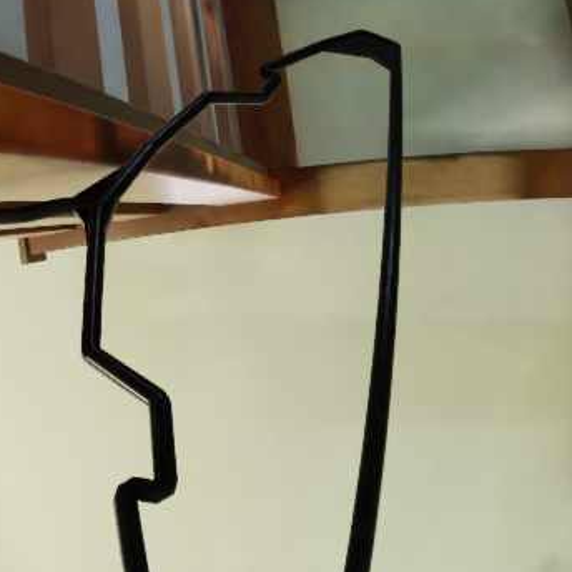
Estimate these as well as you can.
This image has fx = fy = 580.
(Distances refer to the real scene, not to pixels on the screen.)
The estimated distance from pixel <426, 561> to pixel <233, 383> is 52 centimeters.
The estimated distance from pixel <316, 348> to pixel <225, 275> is 20 centimeters.
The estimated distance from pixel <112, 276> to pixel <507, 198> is 69 centimeters.
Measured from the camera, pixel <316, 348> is 99 centimeters away.
